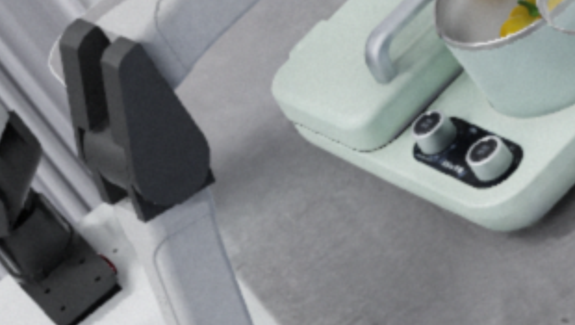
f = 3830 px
Input: Give me the depth of point 459,38. Answer in cm. Use a full sentence.
Output: Seen from the camera, point 459,38 lies at a depth of 317 cm.
Input: Determine whether point 505,168 is positioned at a distance of less than 430 cm from the camera. Answer yes or no.
Output: Yes.
Input: What's the depth to point 34,262? Answer in cm. Use a full sentence.
Output: Judging by eye, point 34,262 is 341 cm from the camera.
Input: How far is point 234,246 from me, looking through this camera? Answer in cm. Use a full sentence.
Output: The camera depth at point 234,246 is 335 cm.
Input: please estimate depth for point 494,225
Answer in cm. Use a full sentence.
Output: Seen from the camera, point 494,225 lies at a depth of 310 cm.
